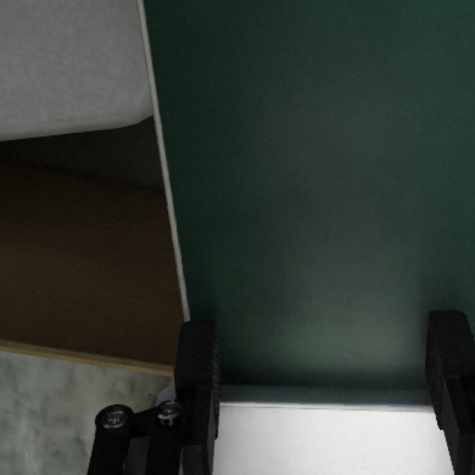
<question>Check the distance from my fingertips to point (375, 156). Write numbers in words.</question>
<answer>forty-six millimetres</answer>
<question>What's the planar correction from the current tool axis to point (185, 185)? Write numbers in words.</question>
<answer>left by twenty-nine millimetres; up by thirty-seven millimetres</answer>
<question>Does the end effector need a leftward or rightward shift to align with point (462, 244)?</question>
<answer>right</answer>
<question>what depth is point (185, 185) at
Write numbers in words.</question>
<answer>one hundred seventy-five millimetres</answer>
